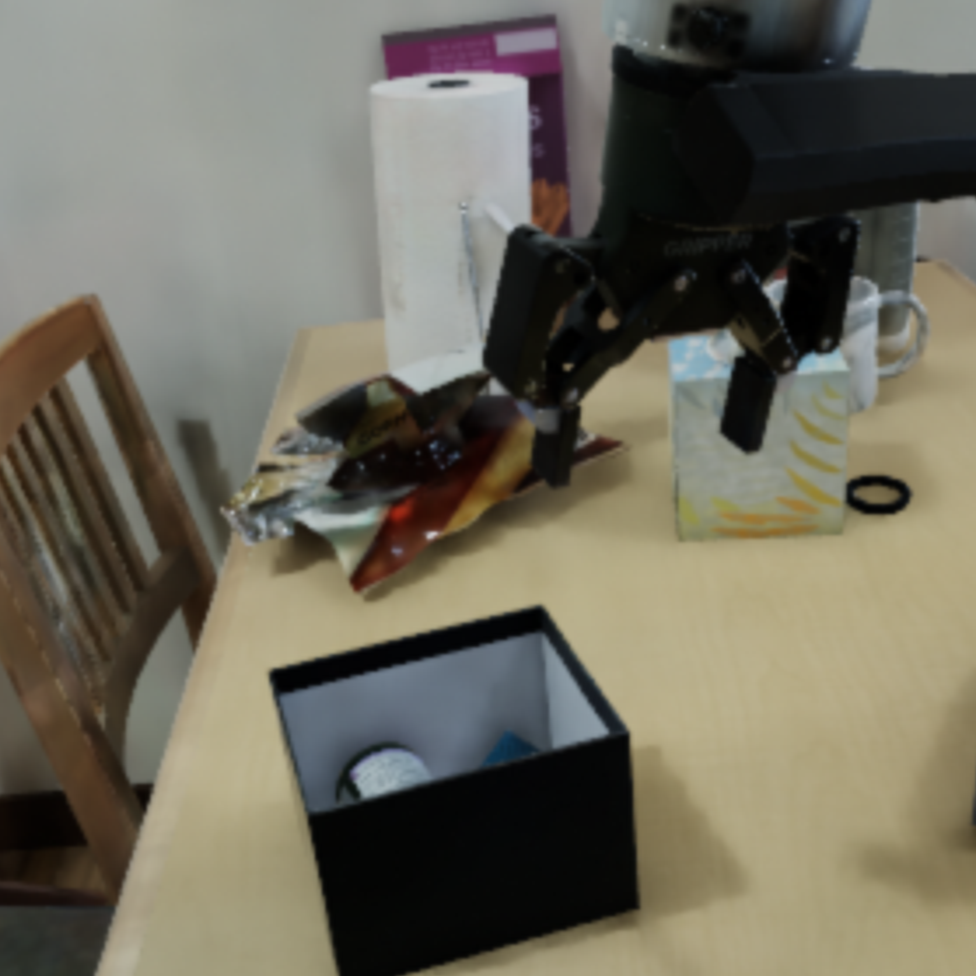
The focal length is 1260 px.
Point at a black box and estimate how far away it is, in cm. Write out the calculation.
Location: (435, 893)
Endpoints: (301, 832), (628, 751)
Span in pixels = sqrt((628 - 301)**2 + (832 - 751)**2) = 337 px
Physical span ~ 15.2 cm
Depth = focal length * physical span / span in pixels = 1260 * 15.2 / 337 = 56.8 cm
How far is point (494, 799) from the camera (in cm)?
56.8
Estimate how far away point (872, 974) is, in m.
0.57
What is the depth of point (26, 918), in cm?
109.2
